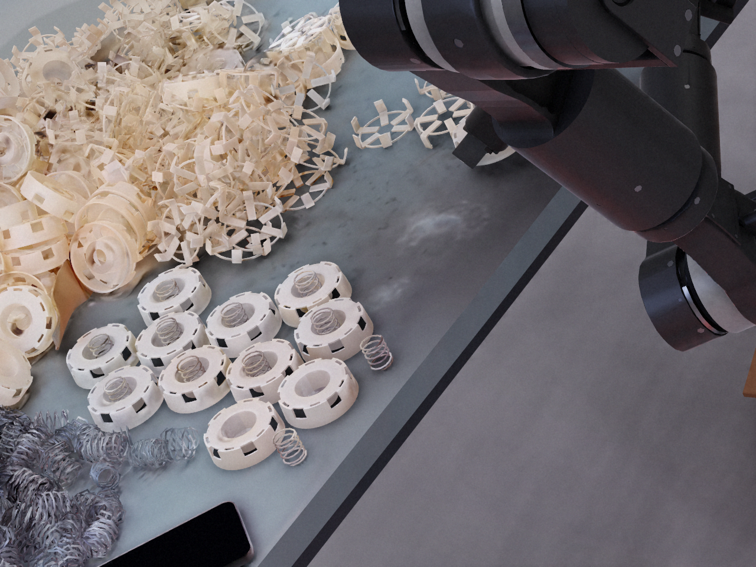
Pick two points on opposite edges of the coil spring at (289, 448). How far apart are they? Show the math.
Physical size ≈ 3.0 cm
Edges: (280, 430), (298, 463)
Size in pixels = √((298 − 280)² + (463 − 430)²) = 38 px
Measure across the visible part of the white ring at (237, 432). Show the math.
Physical size ≈ 6.5 cm
Edges: (208, 451), (279, 416)
Size in pixels = √((279 − 208)² + (451 − 416)²) = 79 px
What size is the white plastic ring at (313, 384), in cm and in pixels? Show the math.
Physical size ≈ 6.8 cm
Edges: (282, 410), (352, 375)
Size in pixels = √((352 − 282)² + (410 − 375)²) = 78 px
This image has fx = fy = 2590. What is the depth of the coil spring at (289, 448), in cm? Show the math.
Distance = focal length × physical size / size in pixels = 2590 × 3.0 / 38 = 204.5 cm
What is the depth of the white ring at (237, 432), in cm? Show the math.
Distance = focal length × physical size / size in pixels = 2590 × 6.5 / 79 = 213.1 cm
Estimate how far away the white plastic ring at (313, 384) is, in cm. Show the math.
Distance = focal length × physical size / size in pixels = 2590 × 6.8 / 78 = 225.8 cm
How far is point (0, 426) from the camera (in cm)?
224.3
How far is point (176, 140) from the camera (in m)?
2.445
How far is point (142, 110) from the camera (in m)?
2.510
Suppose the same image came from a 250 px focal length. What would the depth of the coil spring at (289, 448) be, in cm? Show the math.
Distance = focal length × physical size / size in pixels = 250 × 3.0 / 38 = 19.7 cm
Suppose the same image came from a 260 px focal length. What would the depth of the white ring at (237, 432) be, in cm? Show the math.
Distance = focal length × physical size / size in pixels = 260 × 6.5 / 79 = 21.4 cm
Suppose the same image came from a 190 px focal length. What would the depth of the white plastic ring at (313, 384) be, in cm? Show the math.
Distance = focal length × physical size / size in pixels = 190 × 6.8 / 78 = 16.6 cm
